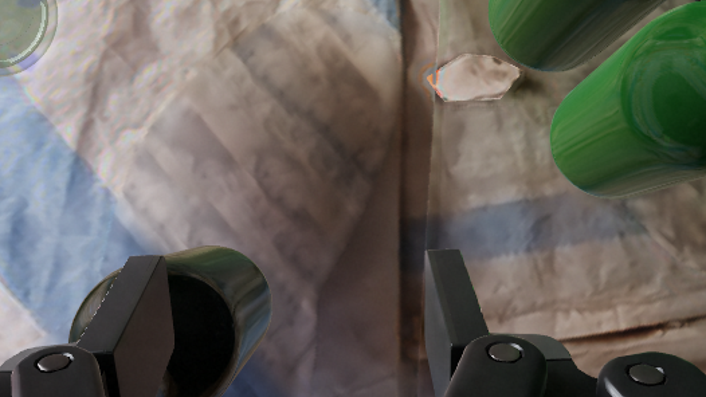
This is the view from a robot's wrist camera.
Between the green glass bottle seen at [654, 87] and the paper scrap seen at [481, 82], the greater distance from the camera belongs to the paper scrap.
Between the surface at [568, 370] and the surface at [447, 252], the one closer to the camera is the surface at [568, 370].
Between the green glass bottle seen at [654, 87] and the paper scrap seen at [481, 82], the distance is 16.3 cm.
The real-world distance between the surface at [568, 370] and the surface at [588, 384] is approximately 0.4 cm.
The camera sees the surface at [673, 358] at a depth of 11.4 cm.
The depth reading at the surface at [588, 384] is 11.9 cm.
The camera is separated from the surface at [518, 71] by 46.7 cm.
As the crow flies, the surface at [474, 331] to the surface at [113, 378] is 5.7 cm.
